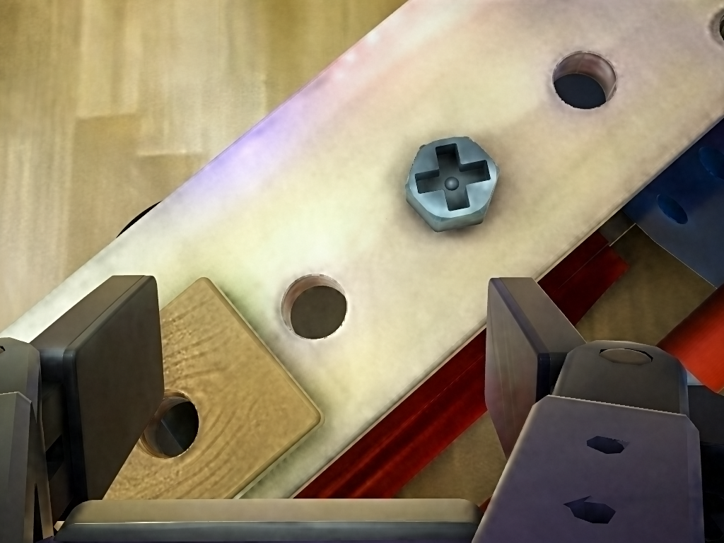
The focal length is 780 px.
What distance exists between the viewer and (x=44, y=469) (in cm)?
7.0

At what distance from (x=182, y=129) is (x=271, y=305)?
16.7 centimetres

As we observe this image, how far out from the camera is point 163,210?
178 millimetres

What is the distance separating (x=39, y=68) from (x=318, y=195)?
0.208 m

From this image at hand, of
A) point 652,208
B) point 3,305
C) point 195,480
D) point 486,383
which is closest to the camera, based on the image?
point 486,383

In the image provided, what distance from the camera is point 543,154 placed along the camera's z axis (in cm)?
17.5

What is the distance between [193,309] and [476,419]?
0.137m

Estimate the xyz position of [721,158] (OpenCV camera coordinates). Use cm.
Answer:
(10.1, -3.2, 21.8)

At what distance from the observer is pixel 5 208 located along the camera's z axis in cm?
31.3

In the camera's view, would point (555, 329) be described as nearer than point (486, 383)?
Yes

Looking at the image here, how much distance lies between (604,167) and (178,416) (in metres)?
0.116

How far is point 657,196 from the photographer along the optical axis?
25.3 centimetres

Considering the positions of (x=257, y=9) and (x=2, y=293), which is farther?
(x=257, y=9)

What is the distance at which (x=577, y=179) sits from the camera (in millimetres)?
173

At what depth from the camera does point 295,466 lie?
16.3 cm

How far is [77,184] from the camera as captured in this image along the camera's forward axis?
0.313 m

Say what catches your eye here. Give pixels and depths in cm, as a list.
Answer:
- grey toy bolt (444, 198): 16.4 cm

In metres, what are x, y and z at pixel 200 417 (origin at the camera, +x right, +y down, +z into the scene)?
(-0.033, 0.030, 0.157)
